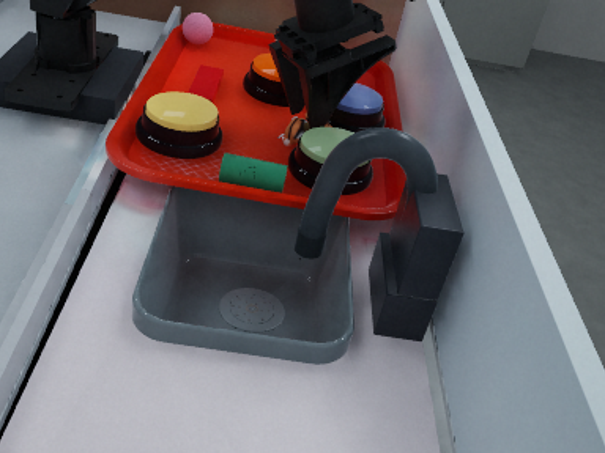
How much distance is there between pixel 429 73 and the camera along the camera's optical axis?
706mm

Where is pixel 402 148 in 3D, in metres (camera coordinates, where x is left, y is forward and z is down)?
(-0.074, 0.493, -0.057)

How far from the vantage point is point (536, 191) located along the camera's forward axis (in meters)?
2.383

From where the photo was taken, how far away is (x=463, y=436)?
44.1 cm

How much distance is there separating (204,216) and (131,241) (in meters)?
0.097

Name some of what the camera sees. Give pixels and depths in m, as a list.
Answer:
- green cylinder block (259, 175): 0.610 m
- pink ball (193, 25): 0.860 m
- yellow button (172, 131): 0.633 m

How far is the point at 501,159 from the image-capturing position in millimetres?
479

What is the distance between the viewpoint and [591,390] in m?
0.306

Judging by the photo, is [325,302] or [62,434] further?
[325,302]

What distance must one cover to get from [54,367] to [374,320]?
24.3 cm

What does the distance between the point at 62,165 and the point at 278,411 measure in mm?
344

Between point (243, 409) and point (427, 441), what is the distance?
0.419ft

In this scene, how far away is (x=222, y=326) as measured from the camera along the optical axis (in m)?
0.594

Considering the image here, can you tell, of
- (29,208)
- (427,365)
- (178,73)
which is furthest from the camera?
(178,73)

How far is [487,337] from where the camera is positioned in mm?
428

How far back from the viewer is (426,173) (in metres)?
0.501

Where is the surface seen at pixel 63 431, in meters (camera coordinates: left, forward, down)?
(0.148, 0.415, 0.128)

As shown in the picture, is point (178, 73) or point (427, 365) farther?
point (178, 73)
